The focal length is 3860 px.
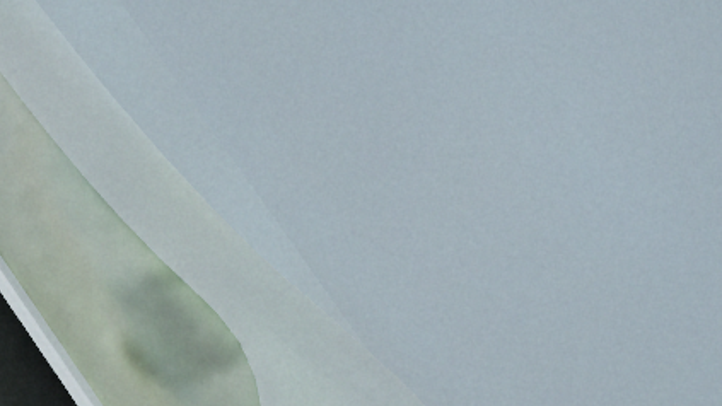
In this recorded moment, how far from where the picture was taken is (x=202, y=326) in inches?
26.36

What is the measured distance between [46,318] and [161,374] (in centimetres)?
3.0

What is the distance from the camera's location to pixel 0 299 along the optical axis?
727 mm

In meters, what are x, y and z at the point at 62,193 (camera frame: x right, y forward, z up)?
(-0.053, 0.684, 0.002)

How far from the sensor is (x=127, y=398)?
0.68 metres

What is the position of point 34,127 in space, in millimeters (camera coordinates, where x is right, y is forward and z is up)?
(-58, 687, 13)

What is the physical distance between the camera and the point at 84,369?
2.269 feet

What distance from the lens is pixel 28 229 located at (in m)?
0.69

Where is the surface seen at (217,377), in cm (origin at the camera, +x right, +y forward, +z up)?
(-2.5, 67.0, -3.0)

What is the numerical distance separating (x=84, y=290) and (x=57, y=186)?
19 millimetres

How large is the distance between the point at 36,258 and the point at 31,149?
0.02 metres

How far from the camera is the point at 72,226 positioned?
2.241ft

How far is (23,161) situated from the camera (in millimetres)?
688

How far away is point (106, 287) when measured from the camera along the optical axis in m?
0.68

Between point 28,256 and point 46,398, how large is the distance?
0.04 meters

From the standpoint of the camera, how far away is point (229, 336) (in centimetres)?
66.7
